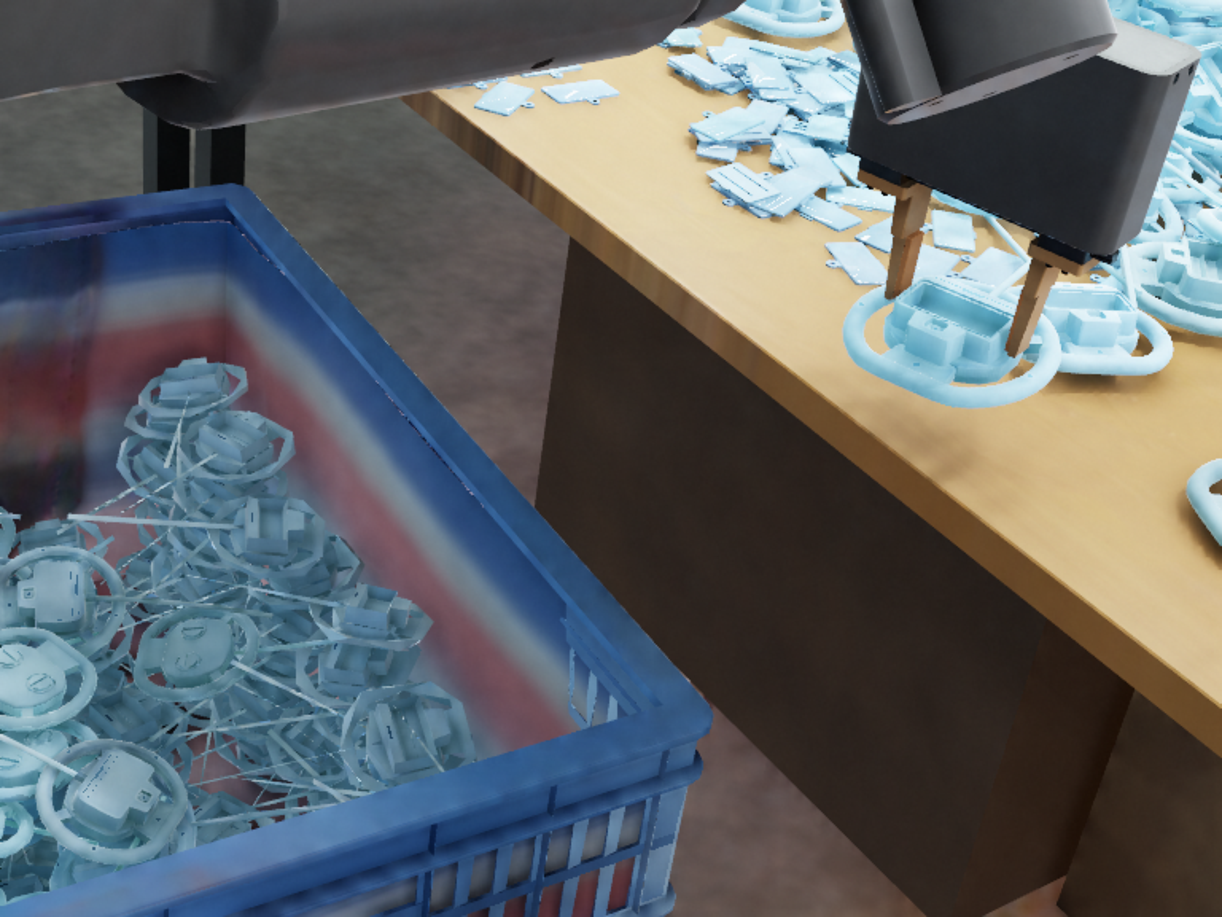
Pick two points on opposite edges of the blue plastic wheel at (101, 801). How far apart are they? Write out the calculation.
True size: about 10.4 cm
Endpoints: (36, 798), (187, 805)
Apparent size = sqrt((187 - 36)^2 + (805 - 798)^2) = 151 px
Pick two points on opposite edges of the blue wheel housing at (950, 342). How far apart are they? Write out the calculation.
True size: about 10.4 cm
Endpoints: (851, 358), (1053, 327)
Apparent size = sqrt((1053 - 851)^2 + (358 - 327)^2) = 204 px
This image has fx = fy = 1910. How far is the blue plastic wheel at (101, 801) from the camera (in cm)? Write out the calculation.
Distance = focal length * true size / apparent size = 1910 * 10.4 / 151 = 131.5 cm
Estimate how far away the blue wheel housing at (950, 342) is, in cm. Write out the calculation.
Distance = focal length * true size / apparent size = 1910 * 10.4 / 204 = 97.4 cm
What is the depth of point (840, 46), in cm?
140.3
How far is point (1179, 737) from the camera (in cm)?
159.7
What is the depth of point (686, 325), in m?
1.063
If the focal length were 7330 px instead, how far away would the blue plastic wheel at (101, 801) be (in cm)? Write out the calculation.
Distance = focal length * true size / apparent size = 7330 * 10.4 / 151 = 504.8 cm
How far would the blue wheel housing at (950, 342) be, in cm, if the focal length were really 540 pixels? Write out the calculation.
Distance = focal length * true size / apparent size = 540 * 10.4 / 204 = 27.5 cm
